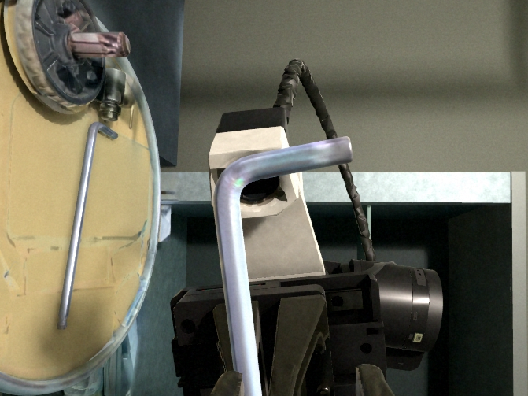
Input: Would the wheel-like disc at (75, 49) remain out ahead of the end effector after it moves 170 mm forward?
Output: Yes
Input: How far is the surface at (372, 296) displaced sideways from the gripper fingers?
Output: 37 mm right
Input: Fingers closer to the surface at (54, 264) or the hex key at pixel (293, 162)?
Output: The hex key at pixel (293, 162)
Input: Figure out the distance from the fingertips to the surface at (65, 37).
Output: Approximately 409 mm
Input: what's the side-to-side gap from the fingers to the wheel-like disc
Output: 195 mm left
